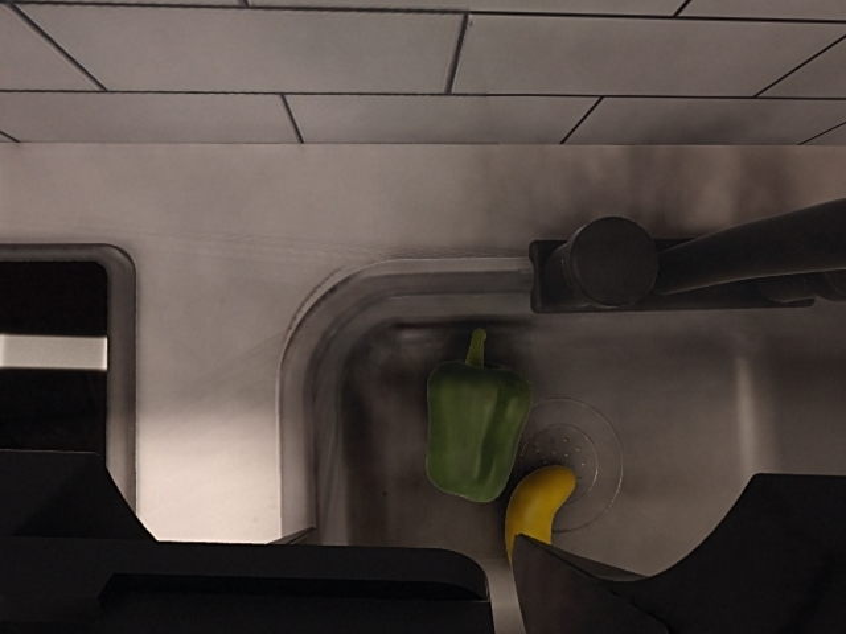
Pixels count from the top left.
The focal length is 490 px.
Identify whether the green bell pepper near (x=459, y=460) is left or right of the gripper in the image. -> Right.
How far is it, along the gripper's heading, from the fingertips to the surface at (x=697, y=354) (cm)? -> Approx. 11.0 cm.
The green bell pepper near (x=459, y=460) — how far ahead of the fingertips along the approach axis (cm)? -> Approx. 4.5 cm.
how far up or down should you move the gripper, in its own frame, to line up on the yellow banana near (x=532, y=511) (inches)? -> 1.7 in down.
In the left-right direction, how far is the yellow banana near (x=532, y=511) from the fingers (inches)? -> 2.0 in to the right.
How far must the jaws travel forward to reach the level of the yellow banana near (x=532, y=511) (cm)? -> Approx. 5.2 cm.
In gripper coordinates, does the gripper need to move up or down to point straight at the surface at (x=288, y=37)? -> Up.
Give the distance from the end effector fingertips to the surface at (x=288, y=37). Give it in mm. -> Approx. 146 mm.
